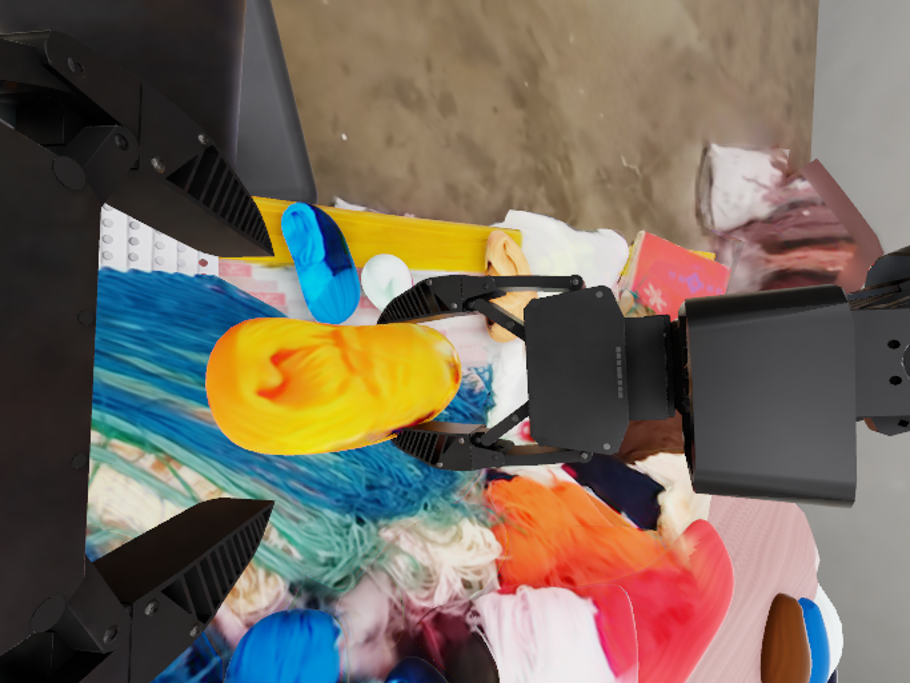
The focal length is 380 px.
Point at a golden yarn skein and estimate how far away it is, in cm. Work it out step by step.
Pixel: (384, 382)
Edges: (205, 386), (459, 386)
Apparent span = 459 − 205 = 254 px
Physical span ≈ 15.0 cm
Distance from the camera = focal length × physical span / apparent span = 380 × 15.0 / 254 = 22.4 cm
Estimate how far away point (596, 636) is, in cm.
32.9
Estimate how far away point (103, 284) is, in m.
0.31
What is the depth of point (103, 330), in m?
0.31
